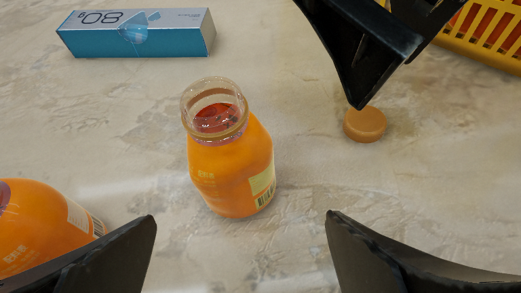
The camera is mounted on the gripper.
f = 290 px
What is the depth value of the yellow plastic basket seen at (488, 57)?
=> Approx. 12.4 in.
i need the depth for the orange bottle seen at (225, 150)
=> Approx. 7.0 in.
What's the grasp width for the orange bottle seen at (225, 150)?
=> Approx. 2.2 in.
